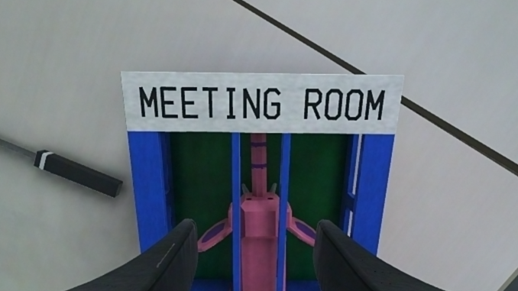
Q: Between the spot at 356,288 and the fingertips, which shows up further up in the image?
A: the fingertips
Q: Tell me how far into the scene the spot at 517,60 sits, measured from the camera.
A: 197 millimetres
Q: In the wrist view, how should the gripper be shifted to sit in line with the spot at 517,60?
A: 187 millimetres to the right, 75 millimetres up
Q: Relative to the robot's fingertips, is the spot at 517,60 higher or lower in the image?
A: higher
